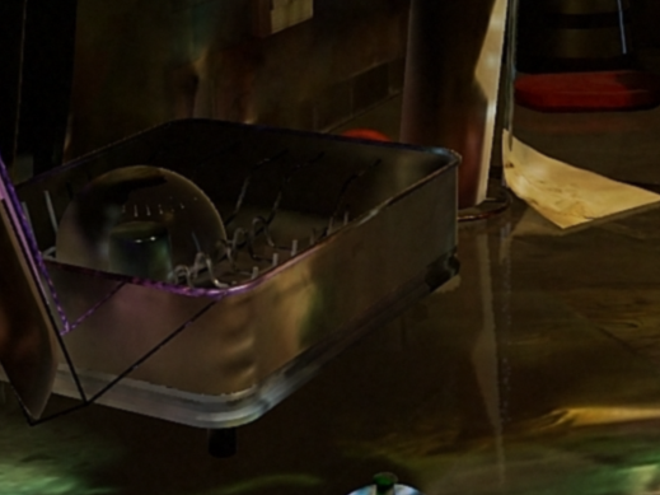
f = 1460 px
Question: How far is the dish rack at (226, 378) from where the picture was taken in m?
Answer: 0.86 metres

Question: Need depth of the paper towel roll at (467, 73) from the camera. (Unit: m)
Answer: 1.30 metres

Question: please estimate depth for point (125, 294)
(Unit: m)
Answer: 0.87 metres

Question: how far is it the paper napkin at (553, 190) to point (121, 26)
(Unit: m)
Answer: 0.44 metres

